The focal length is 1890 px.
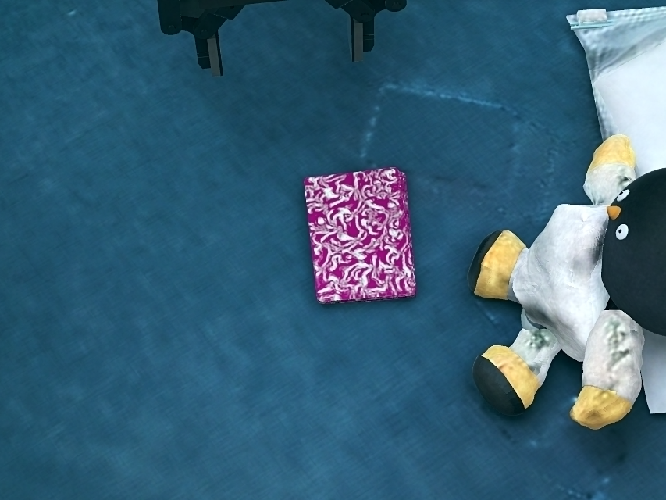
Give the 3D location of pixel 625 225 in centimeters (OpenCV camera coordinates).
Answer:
(15.1, -1.3, 97.9)

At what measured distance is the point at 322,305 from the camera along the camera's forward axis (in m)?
1.094

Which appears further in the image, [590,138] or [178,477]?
[590,138]

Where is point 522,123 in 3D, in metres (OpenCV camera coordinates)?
(0.116, -0.078, 1.158)

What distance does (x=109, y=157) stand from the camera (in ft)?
3.787

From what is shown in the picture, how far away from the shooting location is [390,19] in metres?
1.204

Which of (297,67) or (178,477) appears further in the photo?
(297,67)

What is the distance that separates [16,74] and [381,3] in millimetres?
256

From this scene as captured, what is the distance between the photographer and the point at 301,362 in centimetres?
107.4

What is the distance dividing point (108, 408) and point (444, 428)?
189mm

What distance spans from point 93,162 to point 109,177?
0.015m

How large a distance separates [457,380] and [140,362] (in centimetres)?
18.0

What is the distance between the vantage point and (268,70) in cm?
118.6

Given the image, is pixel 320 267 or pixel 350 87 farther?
pixel 350 87

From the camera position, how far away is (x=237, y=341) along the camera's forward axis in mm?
1083

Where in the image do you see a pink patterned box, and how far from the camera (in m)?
[341,212], 1.122 m

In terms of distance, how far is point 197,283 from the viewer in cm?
110.5

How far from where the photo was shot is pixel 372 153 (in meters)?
1.150
